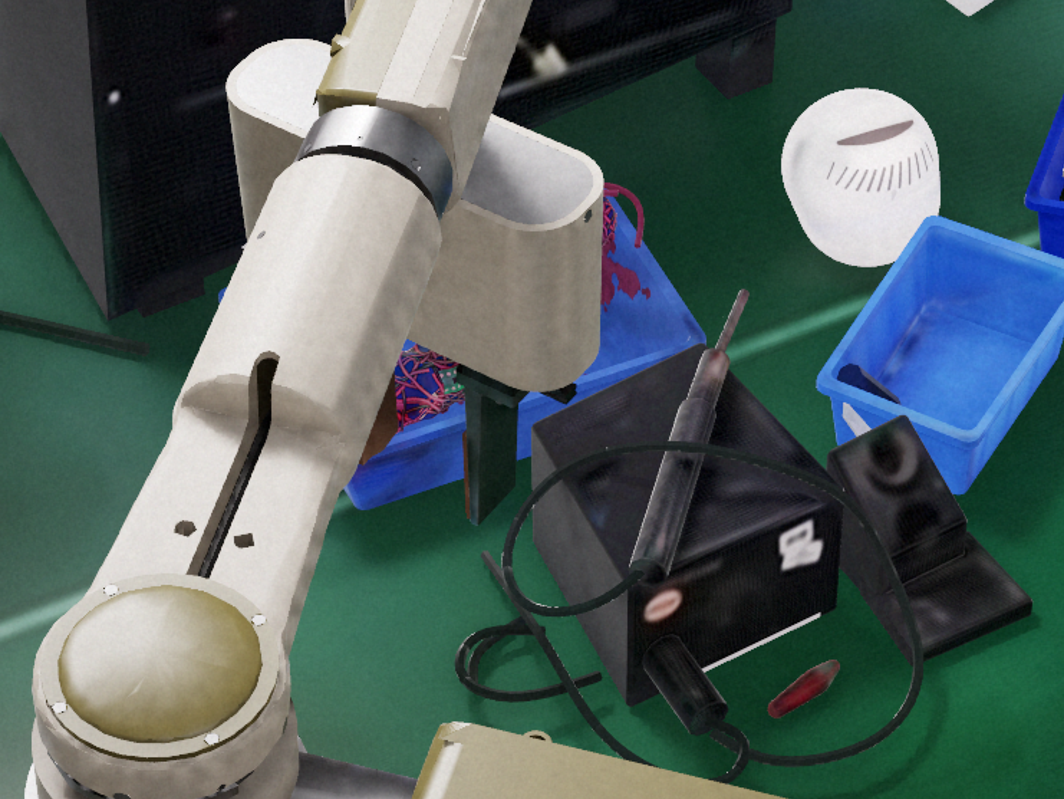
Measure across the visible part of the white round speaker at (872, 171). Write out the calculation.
Real span ~ 8.1 cm
Edges: (795, 211), (934, 141)
Apparent span = sqrt((934 - 795)**2 + (211 - 141)**2) = 156 px
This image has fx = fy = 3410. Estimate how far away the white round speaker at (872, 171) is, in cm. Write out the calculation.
Distance from the camera = focal length * real span / apparent span = 3410 * 8.1 / 156 = 177.1 cm
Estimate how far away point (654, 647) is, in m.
1.55
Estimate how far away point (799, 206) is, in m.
1.77
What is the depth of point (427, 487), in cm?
166.6
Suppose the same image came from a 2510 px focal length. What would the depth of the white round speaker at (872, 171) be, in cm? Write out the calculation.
Distance from the camera = focal length * real span / apparent span = 2510 * 8.1 / 156 = 130.3 cm
